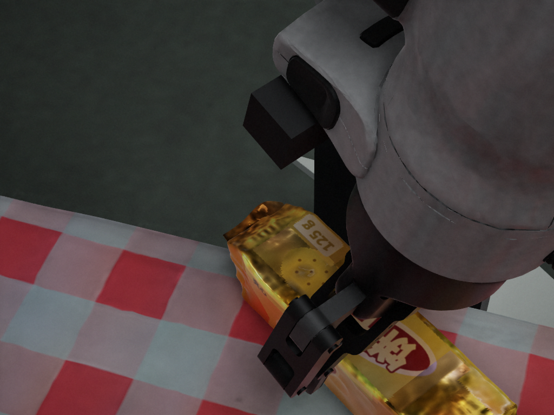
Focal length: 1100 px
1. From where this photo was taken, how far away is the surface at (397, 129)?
roughly 370 mm
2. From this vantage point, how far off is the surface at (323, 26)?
roughly 419 mm
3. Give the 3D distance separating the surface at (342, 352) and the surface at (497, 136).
roughly 196 mm
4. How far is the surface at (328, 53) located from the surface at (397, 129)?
roughly 55 mm
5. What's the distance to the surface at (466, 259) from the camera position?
roughly 390 mm
